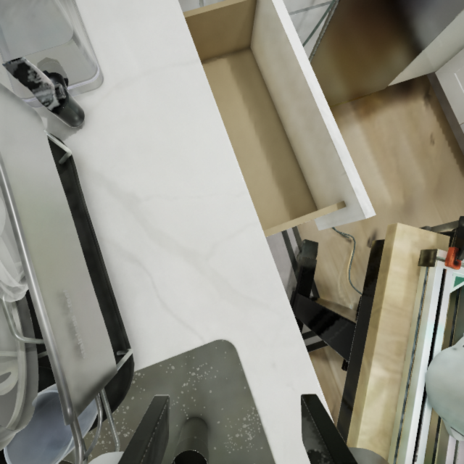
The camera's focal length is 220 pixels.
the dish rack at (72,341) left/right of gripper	left
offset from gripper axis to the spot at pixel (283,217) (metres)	0.114 to the right, 0.146 up
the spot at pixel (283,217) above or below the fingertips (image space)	above
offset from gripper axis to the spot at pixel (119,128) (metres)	0.153 to the left, 0.238 up
